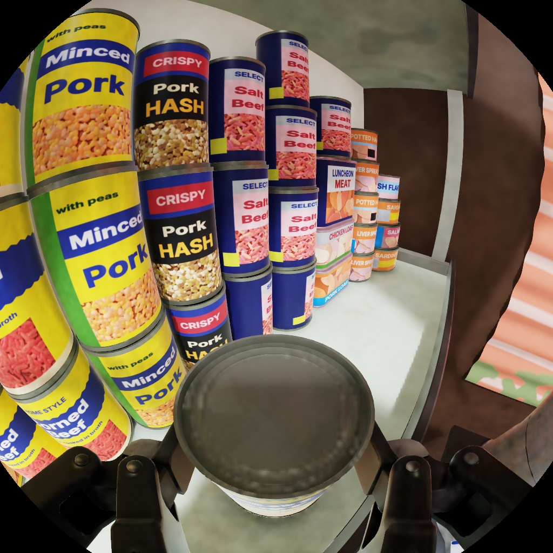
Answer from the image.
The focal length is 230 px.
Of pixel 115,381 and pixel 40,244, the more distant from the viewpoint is pixel 115,381.
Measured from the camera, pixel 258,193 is 0.161 m away.
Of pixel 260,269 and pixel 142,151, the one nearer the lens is pixel 142,151.
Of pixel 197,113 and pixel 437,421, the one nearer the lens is pixel 197,113.
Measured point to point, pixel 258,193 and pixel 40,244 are 0.145 m apart.
